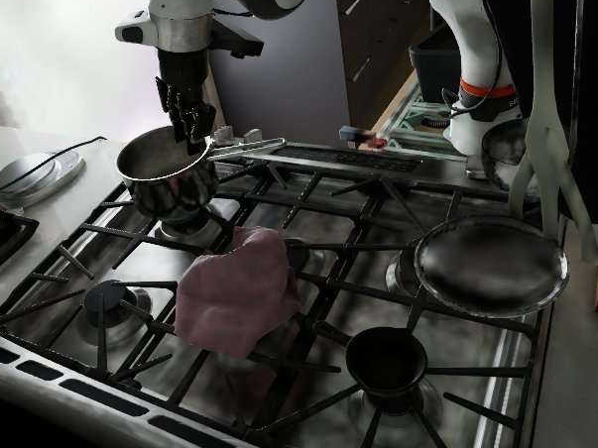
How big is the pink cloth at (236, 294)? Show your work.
Real size ≈ 19.5 cm
Edge pixels: (186, 341), (286, 249)
Size in pixels = sqrt((286 - 186)^2 + (341 - 249)^2) = 136 px
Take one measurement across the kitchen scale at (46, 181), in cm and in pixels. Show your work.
Real size ≈ 20.0 cm
Edge pixels: (3, 206), (83, 158)
Size in pixels = sqrt((83 - 3)^2 + (206 - 158)^2) = 93 px
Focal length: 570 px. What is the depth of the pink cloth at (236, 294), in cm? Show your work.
Distance = focal length * real size / size in pixels = 570 * 19.5 / 136 = 81.7 cm
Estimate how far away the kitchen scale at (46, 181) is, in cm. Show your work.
Distance = focal length * real size / size in pixels = 570 * 20.0 / 93 = 122.6 cm
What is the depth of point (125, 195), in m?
1.16
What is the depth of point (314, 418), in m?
0.73
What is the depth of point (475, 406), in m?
0.62
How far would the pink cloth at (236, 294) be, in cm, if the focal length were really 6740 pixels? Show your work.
Distance = focal length * real size / size in pixels = 6740 * 19.5 / 136 = 966.4 cm
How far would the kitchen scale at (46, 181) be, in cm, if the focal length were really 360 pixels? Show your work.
Distance = focal length * real size / size in pixels = 360 * 20.0 / 93 = 77.4 cm
